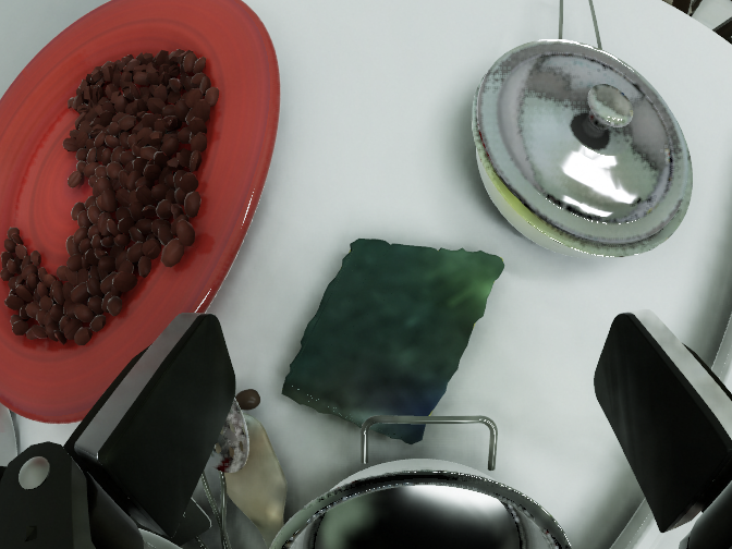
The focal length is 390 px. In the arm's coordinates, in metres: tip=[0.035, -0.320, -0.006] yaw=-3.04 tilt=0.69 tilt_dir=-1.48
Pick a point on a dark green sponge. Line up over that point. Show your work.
Dark green sponge: pixel (407, 297)
Spot straight below the gripper: (411, 335)
Gap right in the image ≈ -0.002 m
Gap up in the image ≈ 0.013 m
Image right, in the arm's axes = (cos(yaw), sin(yaw)) = (cos(-3.04), sin(-3.04)) = (-0.995, -0.101)
Image up, in the arm's axes = (-sin(yaw), cos(yaw)) = (0.101, -0.995)
Move = gap right × image right + gap up × image up = -0.002 × (-0.995, -0.101) + 0.013 × (0.101, -0.995) = (0.003, -0.013) m
Target = tip + move = (0.035, -0.320) + (0.003, -0.013) = (0.038, -0.333) m
Length of the move = √(0.003² + (-0.013)²) = 0.013 m
Already lined up (within 0.02 m)? 0.013 < 0.02, so yes
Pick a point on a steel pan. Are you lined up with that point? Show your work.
Steel pan: pixel (553, 243)
Spot straight below the gripper: (411, 335)
Gap right in the image ≈ 0.054 m
Gap up in the image ≈ 0.034 m
Image right, in the arm's axes = (cos(yaw), sin(yaw)) = (cos(-3.04), sin(-3.04)) = (-0.995, -0.101)
Image up, in the arm's axes = (-sin(yaw), cos(yaw)) = (0.101, -0.995)
Move = gap right × image right + gap up × image up = 0.054 × (-0.995, -0.101) + 0.034 × (0.101, -0.995) = (-0.050, -0.039) m
Target = tip + move = (0.035, -0.320) + (-0.050, -0.039) = (-0.015, -0.359) m
Length of the move = √((-0.050)² + (-0.039)²) = 0.063 m
Lined up (within 0.02 m)? 0.063 ≥ 0.02, so no
